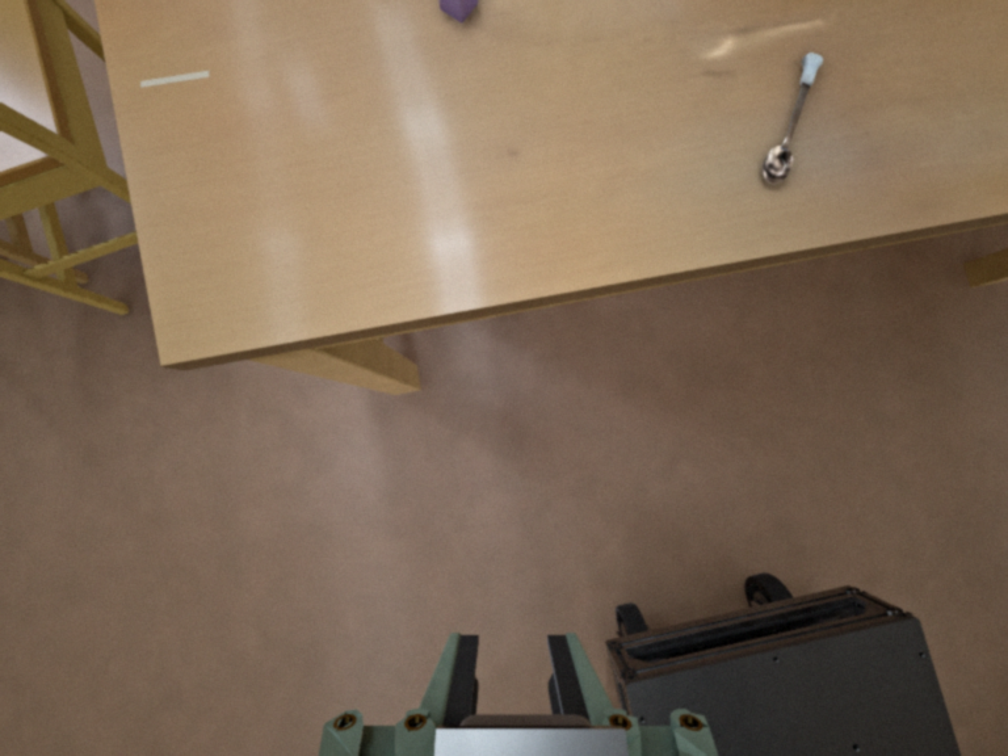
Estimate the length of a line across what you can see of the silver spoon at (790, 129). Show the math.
Real size ≈ 14.1 cm
Opposite edges: (770, 183), (819, 55)
Apparent size = √((819 − 770)² + (183 − 55)²) = 137 px
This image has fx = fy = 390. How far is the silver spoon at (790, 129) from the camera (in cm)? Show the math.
Distance from the camera = focal length × real size / apparent size = 390 × 14.1 / 137 = 40.1 cm
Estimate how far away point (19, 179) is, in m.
0.68
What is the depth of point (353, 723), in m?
0.11
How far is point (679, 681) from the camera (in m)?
0.68
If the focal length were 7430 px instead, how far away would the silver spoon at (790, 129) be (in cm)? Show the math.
Distance from the camera = focal length × real size / apparent size = 7430 × 14.1 / 137 = 764.7 cm
